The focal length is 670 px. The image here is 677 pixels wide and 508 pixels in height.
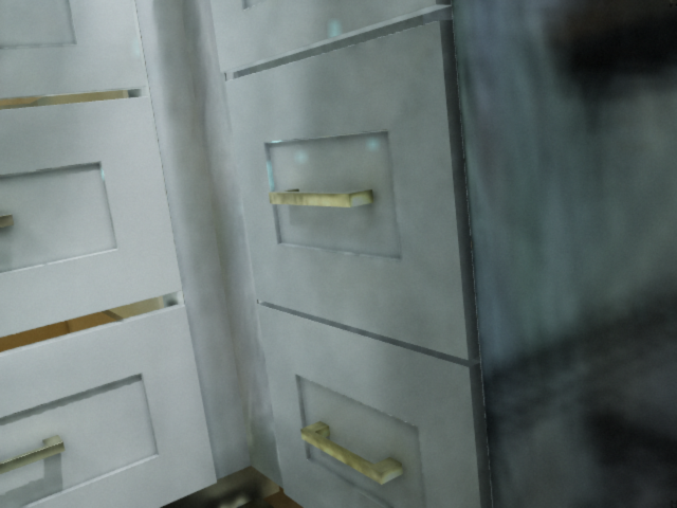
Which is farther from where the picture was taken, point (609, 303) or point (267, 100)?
point (267, 100)

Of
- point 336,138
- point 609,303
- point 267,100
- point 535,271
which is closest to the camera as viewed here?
point 609,303

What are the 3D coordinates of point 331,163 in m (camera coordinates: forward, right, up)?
(0.666, -0.007, 0.090)

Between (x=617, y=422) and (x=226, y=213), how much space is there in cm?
58.9

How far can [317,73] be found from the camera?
0.65 metres

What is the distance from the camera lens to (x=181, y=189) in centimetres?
91.3

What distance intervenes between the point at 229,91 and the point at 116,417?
1.450ft

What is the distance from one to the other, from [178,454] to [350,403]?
1.059 ft

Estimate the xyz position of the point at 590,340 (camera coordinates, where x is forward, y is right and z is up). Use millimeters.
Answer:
(455, 171, -59)

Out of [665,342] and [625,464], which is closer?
[665,342]

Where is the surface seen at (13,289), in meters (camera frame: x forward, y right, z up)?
(0.784, -0.380, -0.041)

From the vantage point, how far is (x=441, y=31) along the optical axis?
50.7 cm

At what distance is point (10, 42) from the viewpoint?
30.08 inches

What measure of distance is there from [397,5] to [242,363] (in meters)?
0.58

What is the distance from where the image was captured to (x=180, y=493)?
927 millimetres

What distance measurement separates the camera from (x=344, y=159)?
25.47 inches

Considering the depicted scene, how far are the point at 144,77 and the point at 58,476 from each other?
518 mm

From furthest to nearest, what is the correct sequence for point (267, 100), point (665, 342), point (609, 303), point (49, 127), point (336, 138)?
point (49, 127), point (267, 100), point (336, 138), point (609, 303), point (665, 342)

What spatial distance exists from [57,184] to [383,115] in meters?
0.44

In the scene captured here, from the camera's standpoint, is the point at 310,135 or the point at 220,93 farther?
the point at 220,93

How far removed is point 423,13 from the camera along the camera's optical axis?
533 mm

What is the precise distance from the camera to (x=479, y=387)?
0.56 m

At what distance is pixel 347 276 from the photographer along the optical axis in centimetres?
67.3
